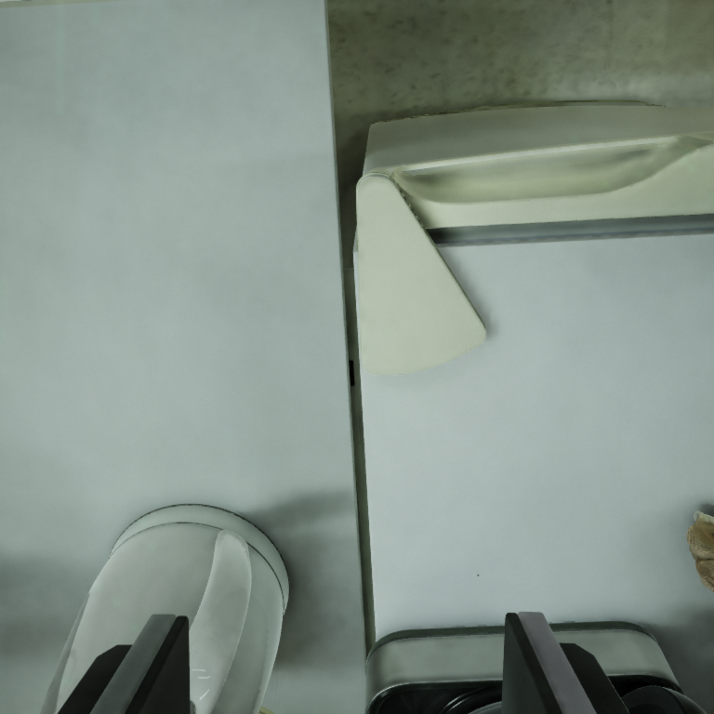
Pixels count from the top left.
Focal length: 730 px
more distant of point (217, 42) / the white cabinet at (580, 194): point (217, 42)
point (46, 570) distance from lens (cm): 64.7
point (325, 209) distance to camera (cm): 53.4
